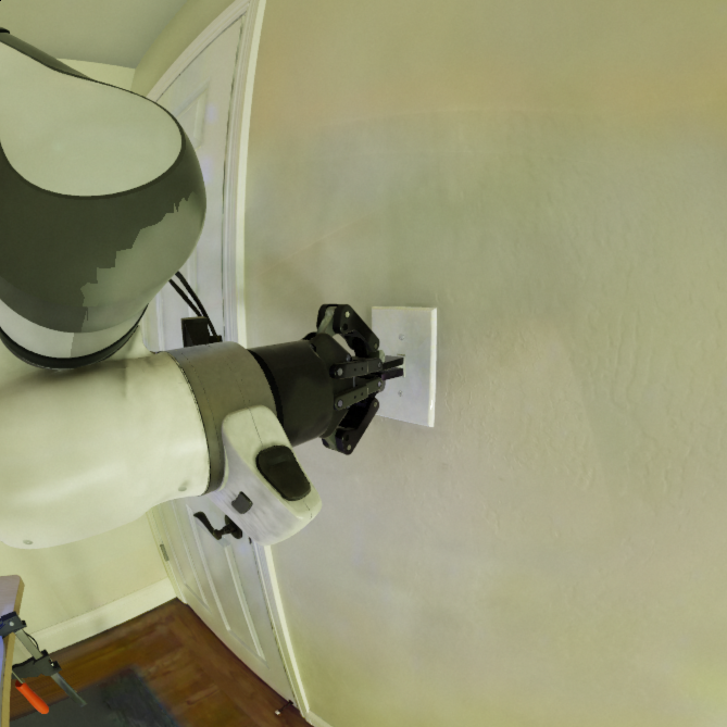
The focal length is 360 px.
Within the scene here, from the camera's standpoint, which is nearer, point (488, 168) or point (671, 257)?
point (671, 257)

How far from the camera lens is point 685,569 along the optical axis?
0.210 m

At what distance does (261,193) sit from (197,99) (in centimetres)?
42.5

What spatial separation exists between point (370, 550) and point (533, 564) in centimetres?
23.3

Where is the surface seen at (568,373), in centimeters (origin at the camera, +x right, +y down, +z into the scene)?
(17.9, 0.7, 28.1)

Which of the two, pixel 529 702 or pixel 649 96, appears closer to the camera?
pixel 649 96

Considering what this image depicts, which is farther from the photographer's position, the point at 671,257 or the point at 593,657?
the point at 593,657

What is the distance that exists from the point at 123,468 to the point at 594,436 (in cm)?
34.2

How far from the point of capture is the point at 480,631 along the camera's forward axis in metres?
0.367

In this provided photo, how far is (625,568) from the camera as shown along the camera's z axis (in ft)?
0.828

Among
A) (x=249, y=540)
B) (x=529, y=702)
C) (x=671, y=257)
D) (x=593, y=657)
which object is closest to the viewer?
(x=671, y=257)

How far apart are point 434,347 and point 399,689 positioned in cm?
65.0

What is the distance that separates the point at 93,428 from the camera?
12.2 cm

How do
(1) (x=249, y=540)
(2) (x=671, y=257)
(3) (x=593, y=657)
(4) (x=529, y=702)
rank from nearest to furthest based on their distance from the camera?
(2) (x=671, y=257) < (3) (x=593, y=657) < (4) (x=529, y=702) < (1) (x=249, y=540)

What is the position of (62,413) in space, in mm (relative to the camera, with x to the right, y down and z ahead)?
(-128, 20, 115)

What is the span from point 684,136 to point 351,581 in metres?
0.696

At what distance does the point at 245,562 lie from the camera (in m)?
0.740

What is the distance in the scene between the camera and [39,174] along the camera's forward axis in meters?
0.062

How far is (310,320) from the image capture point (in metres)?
0.465

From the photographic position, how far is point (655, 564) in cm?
23.1

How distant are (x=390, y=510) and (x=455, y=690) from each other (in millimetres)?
369

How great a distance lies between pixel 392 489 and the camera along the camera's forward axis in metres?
0.422

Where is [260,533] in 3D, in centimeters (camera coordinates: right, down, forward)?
(-6.1, 10.0, 19.1)
